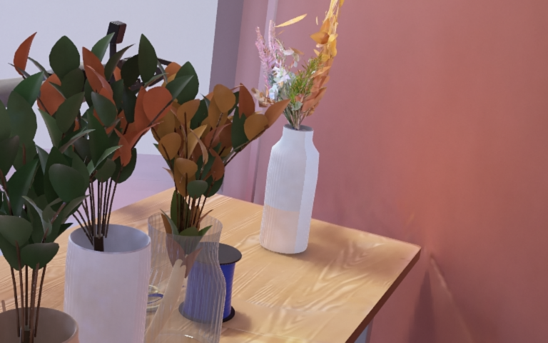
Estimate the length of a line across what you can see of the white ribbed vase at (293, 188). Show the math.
Physical size ~ 9.5 cm
Edge pixels: (266, 185), (315, 191)
Apparent size = sqrt((315 - 266)**2 + (191 - 185)**2) = 49 px
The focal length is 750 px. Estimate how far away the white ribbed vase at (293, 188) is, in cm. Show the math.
Depth = focal length * physical size / apparent size = 750 * 9.5 / 49 = 145.4 cm
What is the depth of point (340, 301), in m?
1.27
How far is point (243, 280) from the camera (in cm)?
130.1
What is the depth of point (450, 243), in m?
1.51
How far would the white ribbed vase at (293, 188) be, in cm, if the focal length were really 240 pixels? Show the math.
Depth = focal length * physical size / apparent size = 240 * 9.5 / 49 = 46.5 cm
